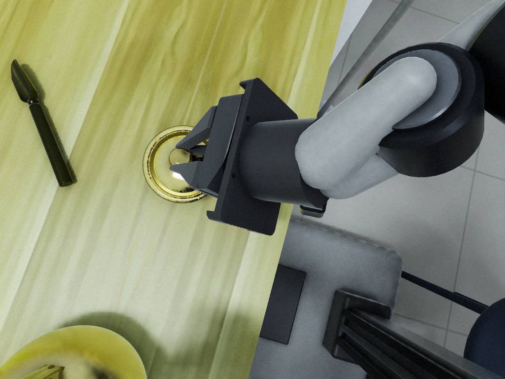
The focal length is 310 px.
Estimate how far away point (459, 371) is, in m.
0.412
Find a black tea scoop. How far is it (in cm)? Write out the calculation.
Location: (60, 172)
Endpoints: (13, 60), (69, 185)
Size in the image = √((69 - 13)² + (185 - 60)²) = 137 px
Real size ≈ 15.2 cm
Depth = focal length × real size / size in the image = 310 × 15.2 / 137 = 34.4 cm
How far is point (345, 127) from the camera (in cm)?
15.3
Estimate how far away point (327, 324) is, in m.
0.840
